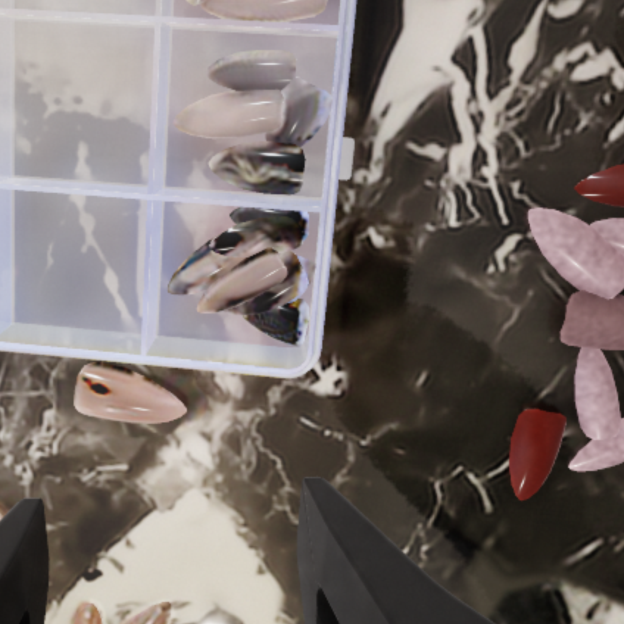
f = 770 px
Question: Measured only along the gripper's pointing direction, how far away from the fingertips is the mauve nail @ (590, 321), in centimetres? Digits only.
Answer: 4.9

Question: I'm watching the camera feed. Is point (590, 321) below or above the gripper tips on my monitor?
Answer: above

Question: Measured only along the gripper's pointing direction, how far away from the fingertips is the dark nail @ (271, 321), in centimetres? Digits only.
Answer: 5.7

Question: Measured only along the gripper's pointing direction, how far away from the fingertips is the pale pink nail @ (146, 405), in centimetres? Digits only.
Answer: 5.8

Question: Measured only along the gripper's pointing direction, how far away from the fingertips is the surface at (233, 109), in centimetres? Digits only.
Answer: 6.8

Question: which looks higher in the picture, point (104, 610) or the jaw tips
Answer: the jaw tips

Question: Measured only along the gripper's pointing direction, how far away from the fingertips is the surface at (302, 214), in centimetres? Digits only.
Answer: 6.2

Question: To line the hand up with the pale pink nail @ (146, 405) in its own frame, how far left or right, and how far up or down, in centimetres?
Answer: left 0.6 and down 2.1

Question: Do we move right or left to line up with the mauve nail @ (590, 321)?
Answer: right

